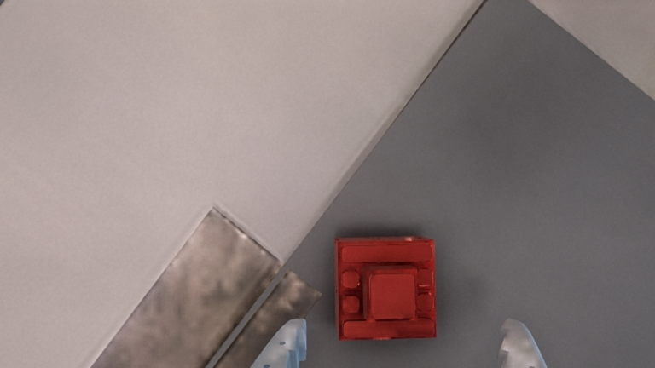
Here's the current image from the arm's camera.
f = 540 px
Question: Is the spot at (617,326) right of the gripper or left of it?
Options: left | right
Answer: right

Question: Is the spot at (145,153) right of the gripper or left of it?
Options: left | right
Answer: left

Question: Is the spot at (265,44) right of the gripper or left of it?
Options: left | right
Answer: left

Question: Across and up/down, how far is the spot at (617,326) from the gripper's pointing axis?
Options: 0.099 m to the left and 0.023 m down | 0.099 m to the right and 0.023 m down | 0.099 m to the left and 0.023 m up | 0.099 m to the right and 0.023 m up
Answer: 0.099 m to the right and 0.023 m down

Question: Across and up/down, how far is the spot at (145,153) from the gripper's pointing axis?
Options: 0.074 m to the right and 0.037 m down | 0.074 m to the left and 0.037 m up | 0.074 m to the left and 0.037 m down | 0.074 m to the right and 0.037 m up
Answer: 0.074 m to the left and 0.037 m up

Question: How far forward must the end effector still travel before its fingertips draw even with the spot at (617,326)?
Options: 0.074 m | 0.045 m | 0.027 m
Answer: 0.027 m

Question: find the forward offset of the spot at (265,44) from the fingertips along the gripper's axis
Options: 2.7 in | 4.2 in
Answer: 2.7 in

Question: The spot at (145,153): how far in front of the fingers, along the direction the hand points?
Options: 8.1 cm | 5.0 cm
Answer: 5.0 cm

